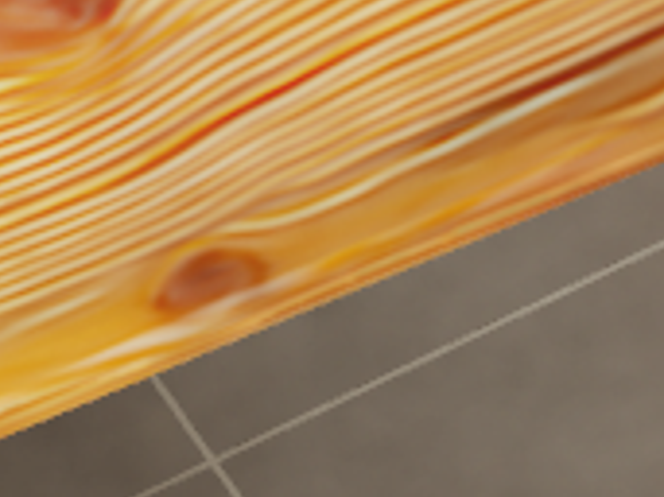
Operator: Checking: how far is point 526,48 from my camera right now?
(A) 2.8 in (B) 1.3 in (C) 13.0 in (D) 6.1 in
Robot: C
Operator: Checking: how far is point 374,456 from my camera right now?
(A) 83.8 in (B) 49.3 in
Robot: B
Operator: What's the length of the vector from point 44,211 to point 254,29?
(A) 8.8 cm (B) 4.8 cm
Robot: B
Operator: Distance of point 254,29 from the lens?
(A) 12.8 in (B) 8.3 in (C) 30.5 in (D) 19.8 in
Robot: A
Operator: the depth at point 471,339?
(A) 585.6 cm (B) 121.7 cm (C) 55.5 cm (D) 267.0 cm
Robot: B
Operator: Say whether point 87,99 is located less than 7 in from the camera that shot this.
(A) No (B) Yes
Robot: A
